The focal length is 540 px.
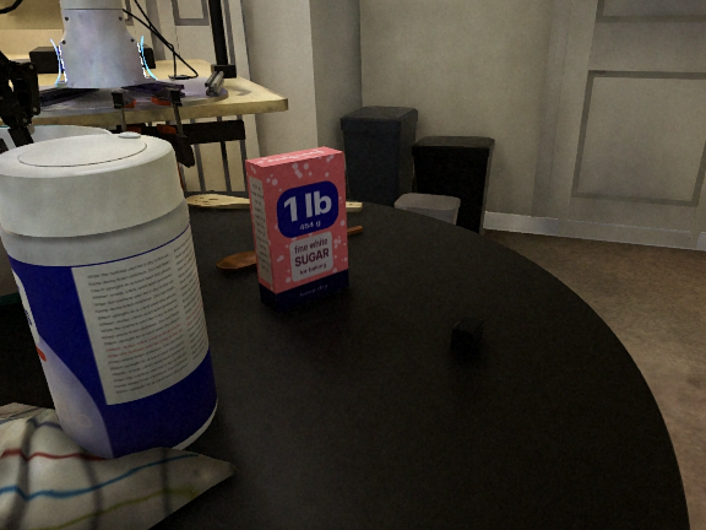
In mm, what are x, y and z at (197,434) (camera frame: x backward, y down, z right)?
(-405, 125, -114)

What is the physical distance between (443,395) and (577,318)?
0.197 m

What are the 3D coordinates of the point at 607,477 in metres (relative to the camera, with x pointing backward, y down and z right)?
(-0.353, 0.144, 0.173)

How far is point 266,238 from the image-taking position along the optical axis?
548 mm

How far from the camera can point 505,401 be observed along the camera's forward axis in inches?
16.92

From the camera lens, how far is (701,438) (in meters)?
1.402

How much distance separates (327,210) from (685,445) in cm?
133.7

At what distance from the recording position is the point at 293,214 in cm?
54.9

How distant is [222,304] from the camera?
60.1 centimetres

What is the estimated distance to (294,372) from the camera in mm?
480

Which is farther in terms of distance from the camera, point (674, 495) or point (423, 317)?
point (423, 317)

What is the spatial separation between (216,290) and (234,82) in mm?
982

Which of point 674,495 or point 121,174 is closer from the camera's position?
point 121,174

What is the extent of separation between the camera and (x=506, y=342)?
0.508 m

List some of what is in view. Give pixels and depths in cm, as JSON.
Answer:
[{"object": "slotted wooden utensil", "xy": [199, 203], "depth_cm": 91.4}, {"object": "brown wooden spoon", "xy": [226, 265], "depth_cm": 68.0}]

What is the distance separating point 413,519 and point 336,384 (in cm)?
15.0

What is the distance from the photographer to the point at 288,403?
0.442 meters
